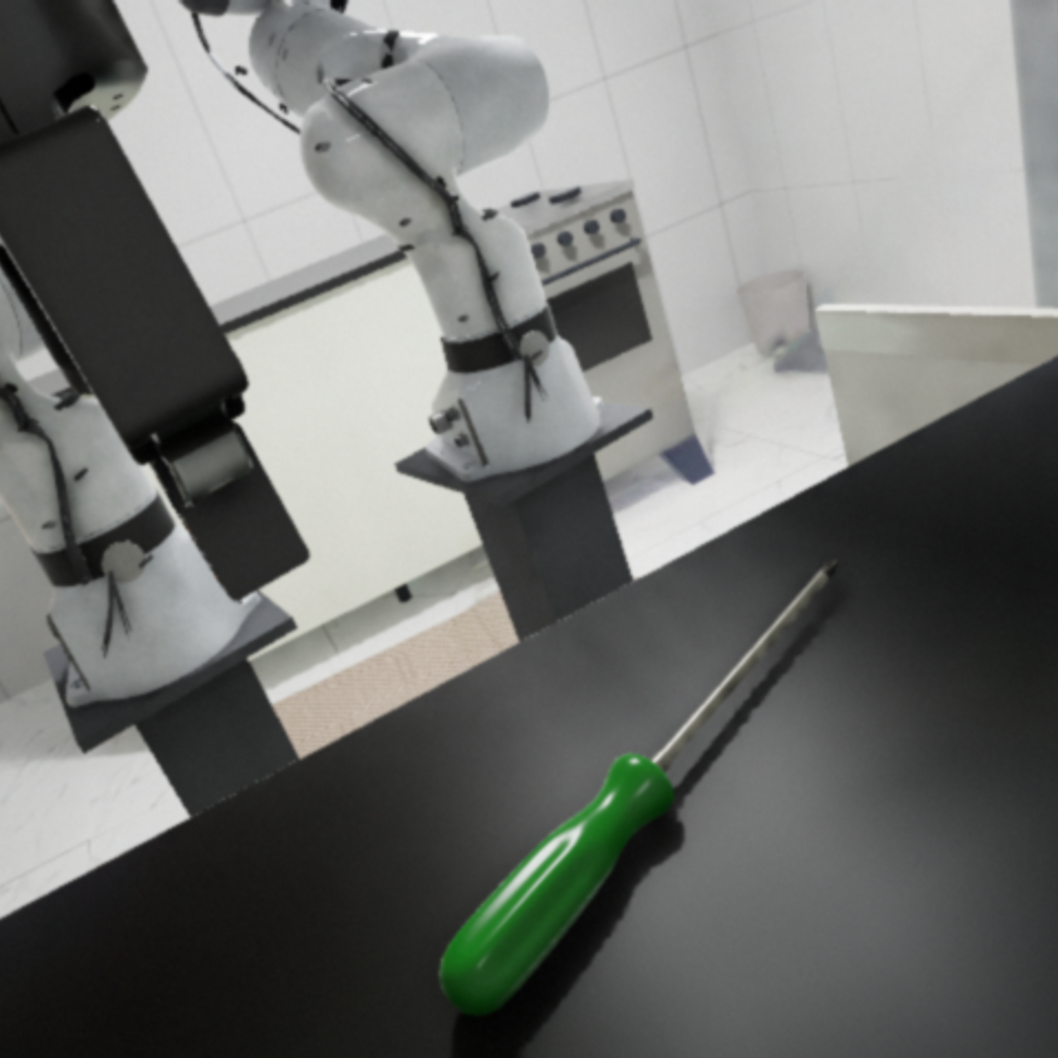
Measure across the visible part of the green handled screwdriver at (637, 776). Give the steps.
Physical size ≈ 2.3 cm
Edges: (616, 758), (670, 804)
Size in the image = √((670 − 616)² + (804 − 758)²) = 71 px
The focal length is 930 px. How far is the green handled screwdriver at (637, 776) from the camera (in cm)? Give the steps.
Depth = focal length × physical size ÷ size in the image = 930 × 2.3 ÷ 71 = 30.1 cm
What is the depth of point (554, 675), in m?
0.427
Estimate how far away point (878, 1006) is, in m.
0.243
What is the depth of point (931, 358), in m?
0.802
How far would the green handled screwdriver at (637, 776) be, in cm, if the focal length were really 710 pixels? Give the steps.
Depth = focal length × physical size ÷ size in the image = 710 × 2.3 ÷ 71 = 23.0 cm
